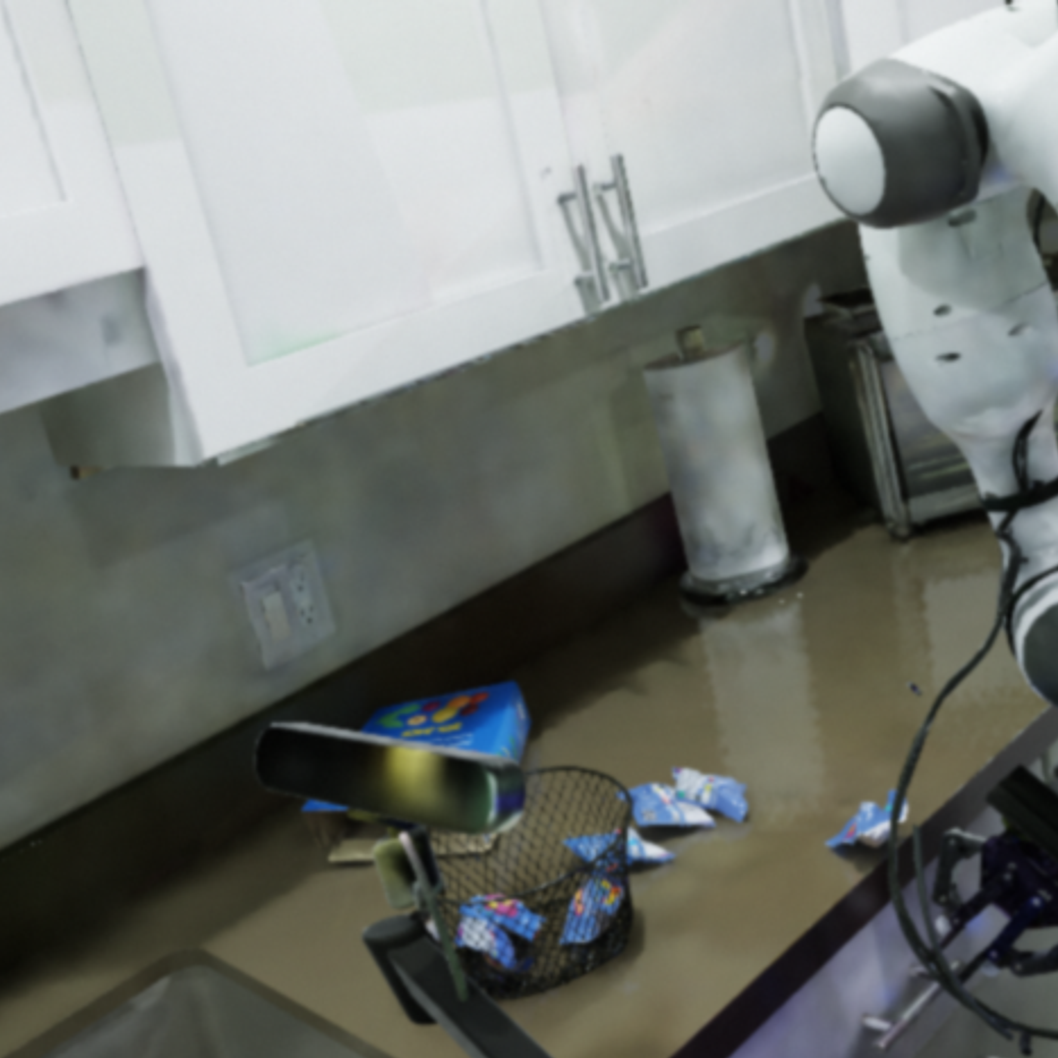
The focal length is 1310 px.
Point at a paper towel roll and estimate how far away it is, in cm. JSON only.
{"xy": [732, 470], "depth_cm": 163.2}
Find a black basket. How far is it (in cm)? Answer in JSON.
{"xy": [551, 984], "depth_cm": 101.0}
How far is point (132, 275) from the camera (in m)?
1.007
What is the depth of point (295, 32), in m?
1.052
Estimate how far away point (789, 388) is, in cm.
200.4
